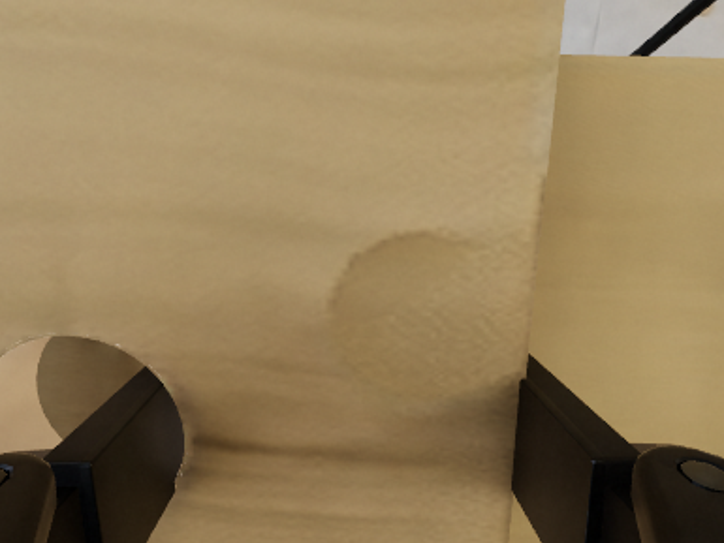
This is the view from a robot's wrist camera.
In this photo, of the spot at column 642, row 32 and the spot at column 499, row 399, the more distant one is the spot at column 642, row 32.
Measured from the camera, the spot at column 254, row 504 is 8.0cm away.
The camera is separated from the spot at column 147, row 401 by 6.8cm.
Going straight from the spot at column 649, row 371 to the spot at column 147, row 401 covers 13.9cm.
